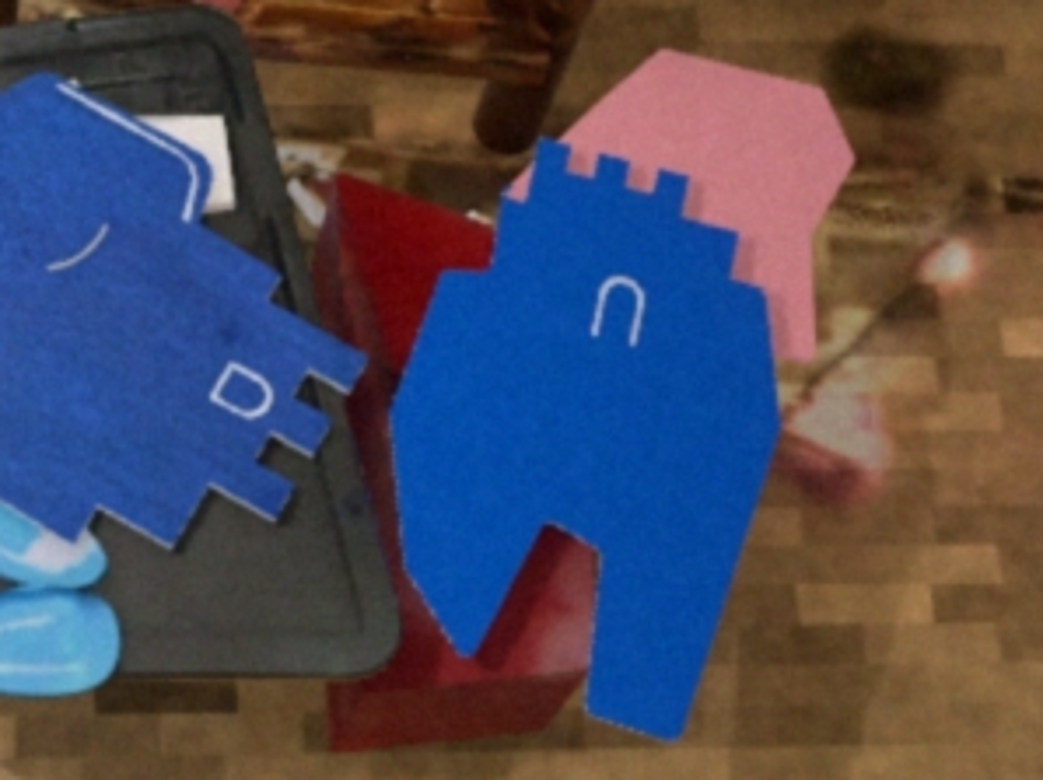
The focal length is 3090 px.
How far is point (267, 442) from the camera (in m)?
3.36
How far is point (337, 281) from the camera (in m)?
3.59
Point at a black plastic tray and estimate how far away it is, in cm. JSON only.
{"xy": [267, 578], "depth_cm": 329.5}
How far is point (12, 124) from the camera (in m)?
3.47
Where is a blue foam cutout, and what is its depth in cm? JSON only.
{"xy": [558, 403], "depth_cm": 344.7}
